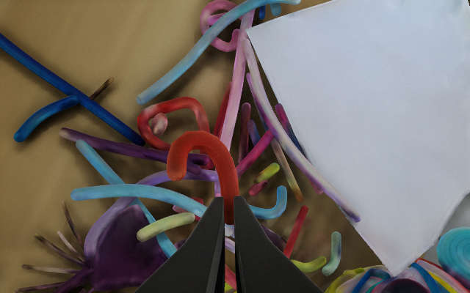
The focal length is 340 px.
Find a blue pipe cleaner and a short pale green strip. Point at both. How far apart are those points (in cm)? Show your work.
Blue pipe cleaner: pixel (42, 72), depth ≈ 19.3 cm
Short pale green strip: pixel (142, 237), depth ≈ 18.3 cm
Offset in the image plane ≈ 10.8 cm
Depth offset = 19.3 − 18.3 = 1.0 cm
Distance = √(offset in the image plane² + depth offset²) = √(10.8² + 1.0²) = 10.8 cm
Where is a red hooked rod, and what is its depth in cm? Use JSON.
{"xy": [175, 151], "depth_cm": 10.7}
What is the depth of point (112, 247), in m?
0.197
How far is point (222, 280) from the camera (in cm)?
10.2
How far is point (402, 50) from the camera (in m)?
0.237
